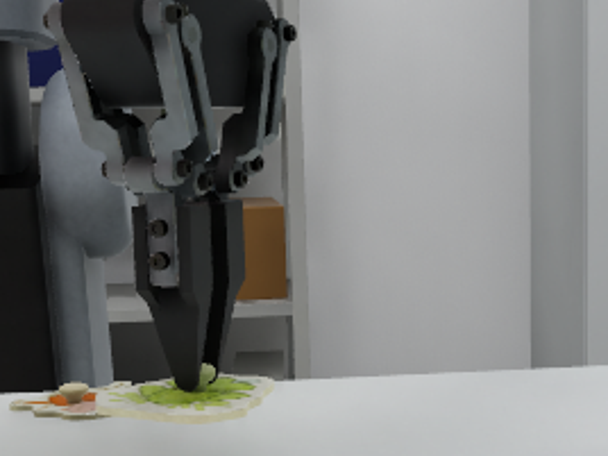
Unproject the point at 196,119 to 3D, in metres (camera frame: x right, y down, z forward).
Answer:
(-0.031, -0.032, 0.344)

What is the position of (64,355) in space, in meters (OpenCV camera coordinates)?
(-0.176, 0.095, 0.868)

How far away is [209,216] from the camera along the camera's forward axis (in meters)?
0.363

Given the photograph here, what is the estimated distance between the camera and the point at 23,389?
0.862m

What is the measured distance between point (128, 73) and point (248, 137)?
54 mm

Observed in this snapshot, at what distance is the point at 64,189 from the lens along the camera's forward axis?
81.9 centimetres

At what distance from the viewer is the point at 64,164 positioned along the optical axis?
0.816 metres

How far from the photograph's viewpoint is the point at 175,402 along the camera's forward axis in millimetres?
362

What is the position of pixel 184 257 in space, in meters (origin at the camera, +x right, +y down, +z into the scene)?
(-0.036, 0.009, 0.353)

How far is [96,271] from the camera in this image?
3.012 feet

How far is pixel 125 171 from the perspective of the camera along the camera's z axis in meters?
0.346

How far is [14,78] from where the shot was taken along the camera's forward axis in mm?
854

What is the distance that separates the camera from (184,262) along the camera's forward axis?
354 mm
